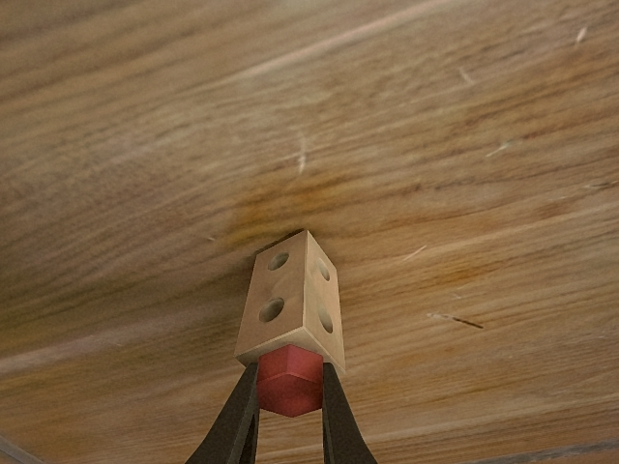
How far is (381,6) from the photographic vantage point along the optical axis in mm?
118

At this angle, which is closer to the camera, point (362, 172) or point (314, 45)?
point (314, 45)

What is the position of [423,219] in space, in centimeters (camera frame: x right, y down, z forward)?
(5.5, -0.6, 16.5)

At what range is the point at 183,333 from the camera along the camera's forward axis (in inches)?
8.24

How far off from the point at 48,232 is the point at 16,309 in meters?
0.067

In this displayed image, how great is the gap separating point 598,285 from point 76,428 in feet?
1.234

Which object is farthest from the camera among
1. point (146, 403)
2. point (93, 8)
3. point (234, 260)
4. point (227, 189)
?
point (146, 403)

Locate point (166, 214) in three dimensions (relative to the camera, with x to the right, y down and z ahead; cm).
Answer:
(-6.8, -0.9, 16.3)

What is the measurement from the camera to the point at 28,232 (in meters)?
0.168

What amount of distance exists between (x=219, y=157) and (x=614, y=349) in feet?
0.889

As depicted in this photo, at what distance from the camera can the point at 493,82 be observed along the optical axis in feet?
0.432

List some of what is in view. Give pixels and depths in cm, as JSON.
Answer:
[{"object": "wooden block", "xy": [303, 294], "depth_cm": 12.5}, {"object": "red screw", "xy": [287, 384], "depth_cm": 10.8}]

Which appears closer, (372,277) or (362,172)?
(362,172)

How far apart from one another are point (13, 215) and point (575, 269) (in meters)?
0.287

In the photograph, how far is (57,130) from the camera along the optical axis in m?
0.140

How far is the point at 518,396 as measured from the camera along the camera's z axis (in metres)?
0.249

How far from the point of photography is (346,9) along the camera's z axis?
11.8 cm

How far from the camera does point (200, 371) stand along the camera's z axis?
230 mm
